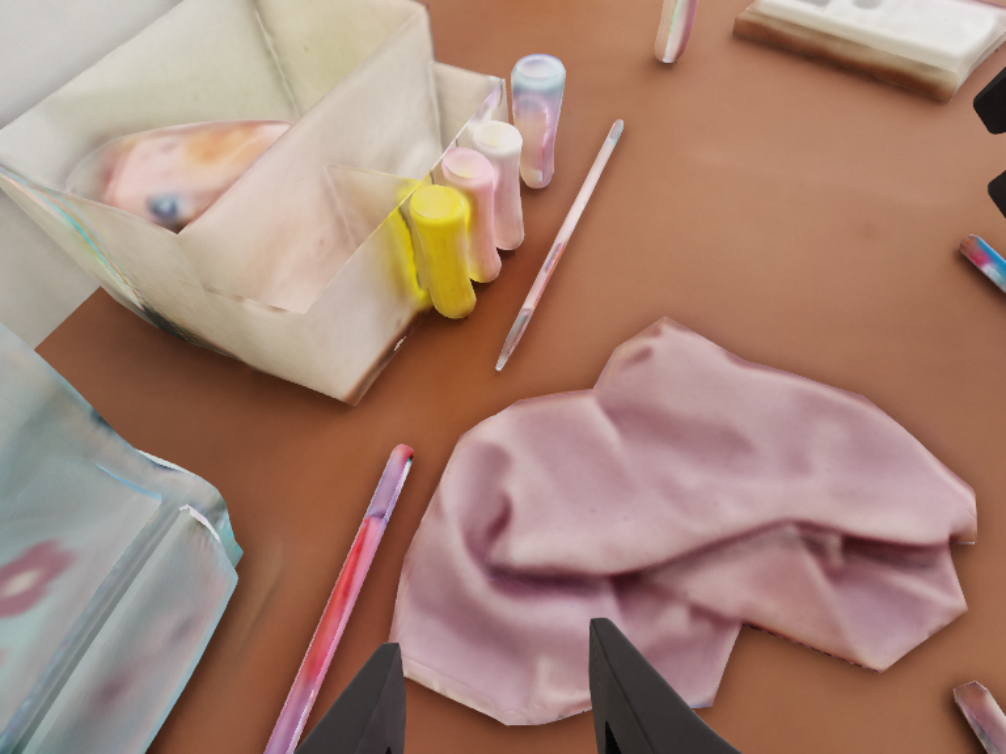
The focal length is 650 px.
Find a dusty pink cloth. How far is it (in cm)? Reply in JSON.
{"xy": [650, 483], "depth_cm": 24.5}
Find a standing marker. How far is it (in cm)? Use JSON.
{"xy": [675, 12], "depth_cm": 36.8}
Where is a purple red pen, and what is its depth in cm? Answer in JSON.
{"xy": [308, 693], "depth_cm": 21.9}
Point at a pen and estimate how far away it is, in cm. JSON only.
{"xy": [985, 723], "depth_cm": 19.7}
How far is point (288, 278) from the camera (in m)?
0.283
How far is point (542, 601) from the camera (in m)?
0.221
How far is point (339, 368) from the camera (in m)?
0.264
